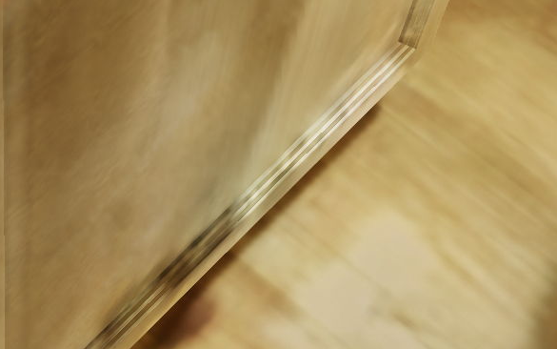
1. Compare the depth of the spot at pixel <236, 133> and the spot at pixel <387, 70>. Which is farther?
the spot at pixel <387, 70>
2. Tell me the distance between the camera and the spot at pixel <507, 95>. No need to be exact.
127 centimetres
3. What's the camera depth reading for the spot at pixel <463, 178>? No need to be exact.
121 centimetres
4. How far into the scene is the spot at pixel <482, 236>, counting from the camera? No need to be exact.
119 centimetres
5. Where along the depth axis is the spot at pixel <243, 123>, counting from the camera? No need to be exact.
88 centimetres
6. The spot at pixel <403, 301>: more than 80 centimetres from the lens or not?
yes
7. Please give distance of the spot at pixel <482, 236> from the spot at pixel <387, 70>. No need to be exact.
20 centimetres
